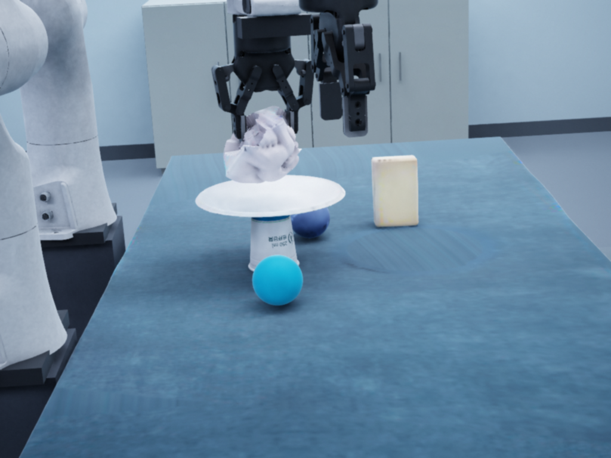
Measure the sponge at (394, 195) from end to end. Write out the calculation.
Actual span ≈ 10.9 cm
Endpoints: (393, 155), (396, 225)
Apparent span = sqrt((396 - 393)^2 + (225 - 155)^2) = 70 px
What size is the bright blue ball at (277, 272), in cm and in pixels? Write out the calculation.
Actual span ≈ 6.2 cm
Endpoints: (277, 254), (277, 305)
Apparent span = 305 - 254 = 51 px
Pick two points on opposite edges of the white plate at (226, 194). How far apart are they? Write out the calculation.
Actual span ≈ 20.4 cm
Endpoints: (196, 203), (344, 190)
Apparent span = sqrt((344 - 196)^2 + (203 - 190)^2) = 149 px
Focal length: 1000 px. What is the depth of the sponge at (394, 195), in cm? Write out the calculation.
Depth = focal length * actual span / apparent span = 1000 * 10.9 / 70 = 155.7 cm
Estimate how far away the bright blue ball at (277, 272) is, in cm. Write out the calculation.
Depth = focal length * actual span / apparent span = 1000 * 6.2 / 51 = 121.6 cm
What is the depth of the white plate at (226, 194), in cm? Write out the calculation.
Depth = focal length * actual span / apparent span = 1000 * 20.4 / 149 = 136.9 cm
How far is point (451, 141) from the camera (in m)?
2.13
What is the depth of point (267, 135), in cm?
129.8
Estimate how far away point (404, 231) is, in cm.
152.6
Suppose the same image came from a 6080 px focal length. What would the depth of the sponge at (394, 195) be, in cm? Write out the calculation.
Depth = focal length * actual span / apparent span = 6080 * 10.9 / 70 = 946.7 cm
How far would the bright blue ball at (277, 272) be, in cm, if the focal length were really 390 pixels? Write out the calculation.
Depth = focal length * actual span / apparent span = 390 * 6.2 / 51 = 47.4 cm
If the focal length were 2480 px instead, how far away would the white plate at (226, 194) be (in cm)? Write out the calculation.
Depth = focal length * actual span / apparent span = 2480 * 20.4 / 149 = 339.5 cm
